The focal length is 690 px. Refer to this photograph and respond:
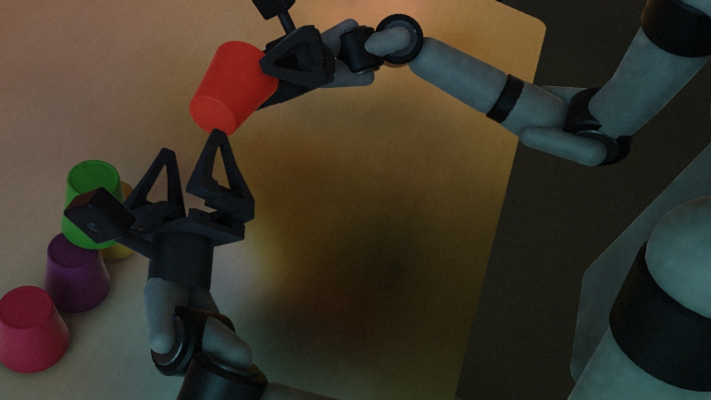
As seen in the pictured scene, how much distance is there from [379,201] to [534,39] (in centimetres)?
59.5

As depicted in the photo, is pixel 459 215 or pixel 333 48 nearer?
pixel 333 48

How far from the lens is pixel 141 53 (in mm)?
1102

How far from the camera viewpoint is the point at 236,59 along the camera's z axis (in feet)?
2.341

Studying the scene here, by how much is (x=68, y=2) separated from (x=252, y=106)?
59.4 cm

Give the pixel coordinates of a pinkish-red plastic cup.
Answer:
[36,311]

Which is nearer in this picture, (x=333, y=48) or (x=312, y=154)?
(x=333, y=48)

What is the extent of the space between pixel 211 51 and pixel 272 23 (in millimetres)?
141

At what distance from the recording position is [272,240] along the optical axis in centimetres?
95.1

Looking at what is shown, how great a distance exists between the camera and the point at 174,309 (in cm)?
58.0

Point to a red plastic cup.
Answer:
(230, 80)

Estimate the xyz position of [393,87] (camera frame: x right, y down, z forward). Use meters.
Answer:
(0.067, -0.197, 1.209)

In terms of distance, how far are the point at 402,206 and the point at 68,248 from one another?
0.481 meters

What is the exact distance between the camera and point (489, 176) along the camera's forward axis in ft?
3.726

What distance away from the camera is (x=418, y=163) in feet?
3.649

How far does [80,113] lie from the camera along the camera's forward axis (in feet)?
3.276

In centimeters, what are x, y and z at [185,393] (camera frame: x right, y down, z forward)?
(-13.1, 14.9, 53.3)

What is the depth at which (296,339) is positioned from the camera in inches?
34.26

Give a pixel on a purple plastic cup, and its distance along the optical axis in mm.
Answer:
[81, 281], 781 mm
